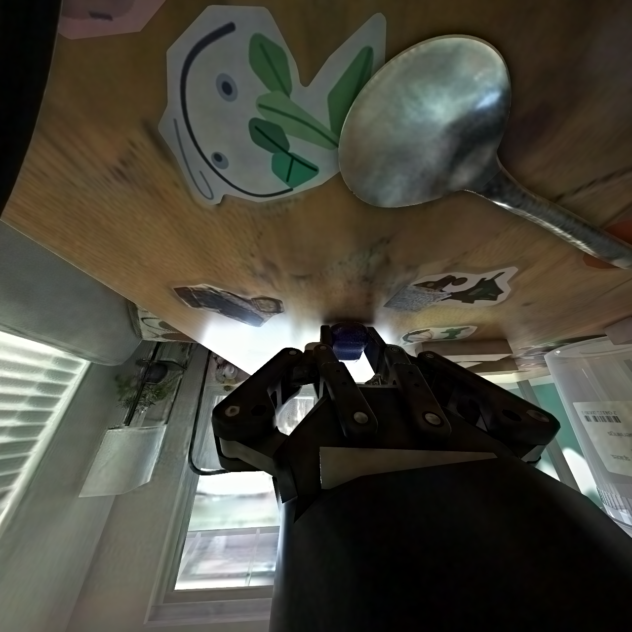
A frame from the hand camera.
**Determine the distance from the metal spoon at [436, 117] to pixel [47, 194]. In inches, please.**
5.1 inches

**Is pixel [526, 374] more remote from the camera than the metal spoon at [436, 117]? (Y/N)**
Y

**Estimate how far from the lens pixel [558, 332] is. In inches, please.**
6.8 inches

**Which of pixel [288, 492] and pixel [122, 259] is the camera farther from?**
pixel [122, 259]

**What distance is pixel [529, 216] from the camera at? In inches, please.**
2.6 inches

